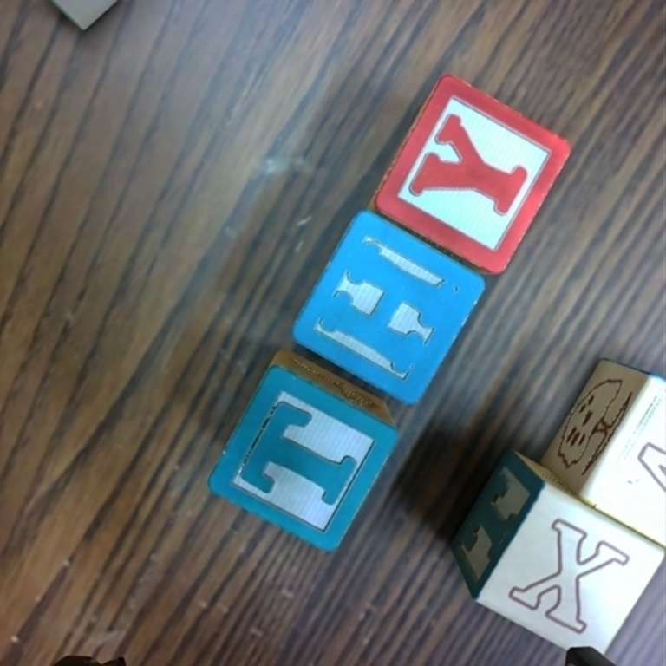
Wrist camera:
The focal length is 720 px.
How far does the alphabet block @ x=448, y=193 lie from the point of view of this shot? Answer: The z-distance from the camera to the alphabet block @ x=448, y=193 is 14.3 cm.
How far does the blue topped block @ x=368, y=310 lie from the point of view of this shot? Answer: Seen from the camera, the blue topped block @ x=368, y=310 lies at a depth of 14.5 cm.
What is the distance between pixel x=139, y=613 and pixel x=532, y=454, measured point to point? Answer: The real-world distance between pixel x=139, y=613 and pixel x=532, y=454 is approximately 10.7 cm.
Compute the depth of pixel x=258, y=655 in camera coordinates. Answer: Measured from the camera, pixel x=258, y=655 is 18.3 cm away.
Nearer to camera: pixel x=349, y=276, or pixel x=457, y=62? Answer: Depth-wise, of pixel x=349, y=276 and pixel x=457, y=62, the nearer is pixel x=349, y=276.
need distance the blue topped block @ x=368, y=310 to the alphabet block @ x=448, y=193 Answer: A string stretched from the blue topped block @ x=368, y=310 to the alphabet block @ x=448, y=193 would measure 2.8 cm.
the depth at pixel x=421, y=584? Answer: Pixel x=421, y=584 has a depth from the camera of 18.1 cm.
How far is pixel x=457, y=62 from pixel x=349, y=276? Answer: Measured point to point, pixel x=457, y=62 and pixel x=349, y=276 are 6.5 cm apart.
